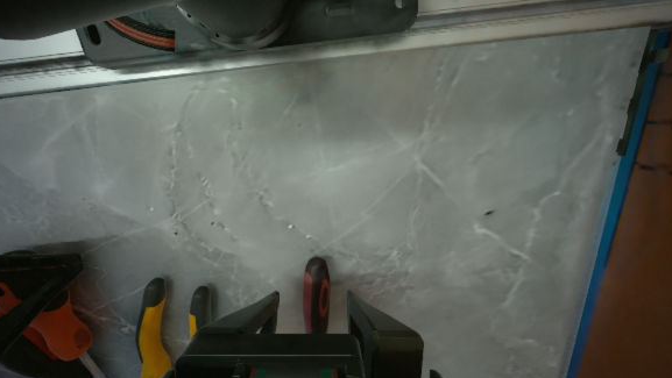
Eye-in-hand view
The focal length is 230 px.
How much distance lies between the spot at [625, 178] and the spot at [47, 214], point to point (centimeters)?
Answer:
I'd say 49.2 cm.
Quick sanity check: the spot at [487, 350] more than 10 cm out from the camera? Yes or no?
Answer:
Yes.
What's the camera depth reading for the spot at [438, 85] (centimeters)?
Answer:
Estimated at 15.7 cm.
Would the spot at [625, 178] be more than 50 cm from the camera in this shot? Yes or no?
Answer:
No.
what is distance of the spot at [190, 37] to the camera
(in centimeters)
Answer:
I'd say 12.7 cm.
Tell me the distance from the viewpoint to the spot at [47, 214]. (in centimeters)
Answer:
Roughly 16.1 cm.
